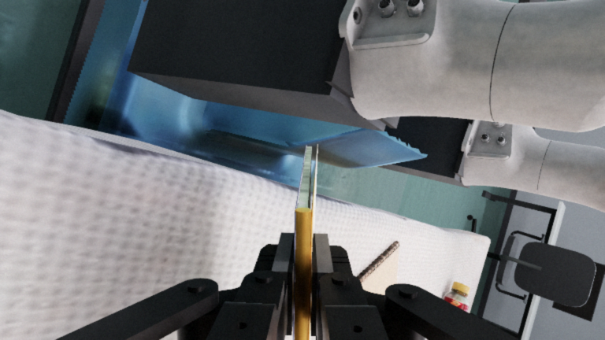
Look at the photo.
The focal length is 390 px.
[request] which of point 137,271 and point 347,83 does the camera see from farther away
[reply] point 347,83
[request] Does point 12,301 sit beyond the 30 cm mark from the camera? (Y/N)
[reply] N
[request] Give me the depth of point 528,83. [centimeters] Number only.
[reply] 31.9
